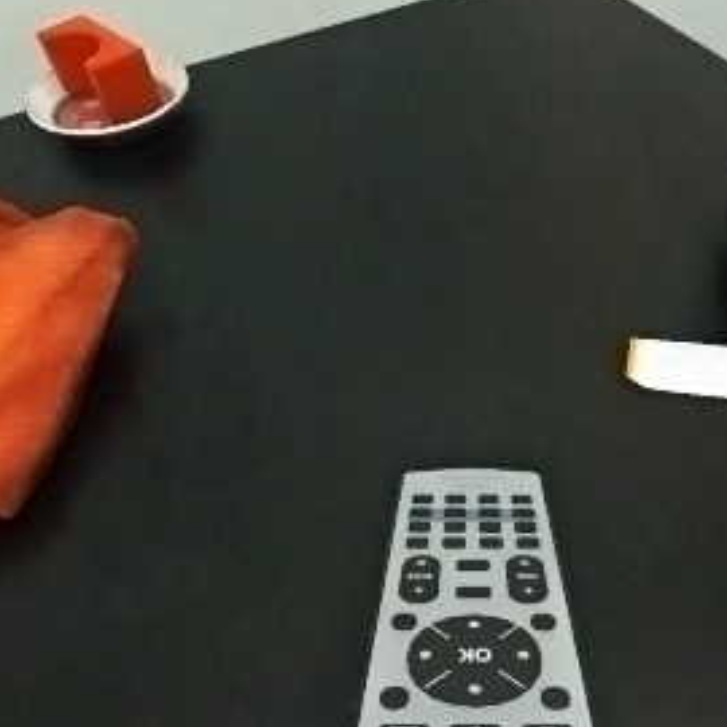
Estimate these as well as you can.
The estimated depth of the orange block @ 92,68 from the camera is 41.4cm.
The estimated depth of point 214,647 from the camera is 21.6cm.
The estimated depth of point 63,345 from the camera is 29.3cm.
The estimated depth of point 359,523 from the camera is 24.2cm.
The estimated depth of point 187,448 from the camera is 27.8cm.
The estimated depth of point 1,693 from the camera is 21.6cm.
